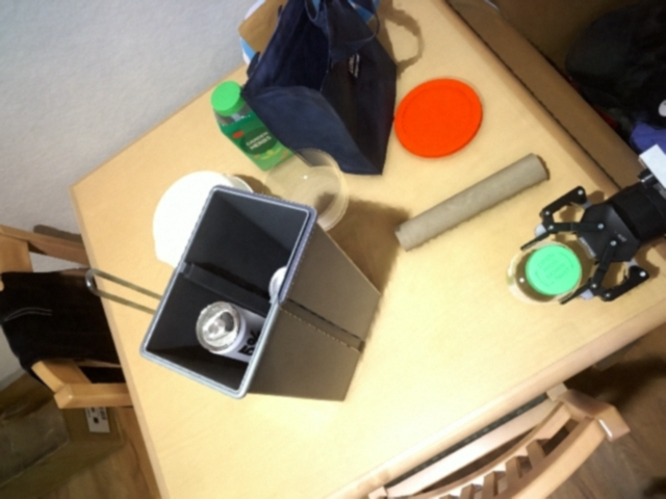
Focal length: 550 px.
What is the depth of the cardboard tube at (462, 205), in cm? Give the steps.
Real size ≈ 25.1 cm
Opposite edges: (398, 239), (542, 164)
Size in pixels = √((542 - 398)² + (239 - 164)²) = 162 px
Distance from the camera = focal length × real size / size in pixels = 550 × 25.1 / 162 = 85.2 cm
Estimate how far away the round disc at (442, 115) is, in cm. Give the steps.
Real size ≈ 15.6 cm
Opposite edges: (397, 139), (478, 98)
Size in pixels = √((478 - 397)² + (139 - 98)²) = 91 px
Distance from the camera = focal length × real size / size in pixels = 550 × 15.6 / 91 = 94.3 cm
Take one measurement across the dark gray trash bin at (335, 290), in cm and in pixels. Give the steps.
Real size ≈ 21.9 cm
Opposite edges: (231, 397), (314, 209)
Size in pixels = √((314 - 231)² + (397 - 209)²) = 206 px
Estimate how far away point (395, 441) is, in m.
0.841
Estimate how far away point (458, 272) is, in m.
0.890
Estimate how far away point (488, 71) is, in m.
0.988
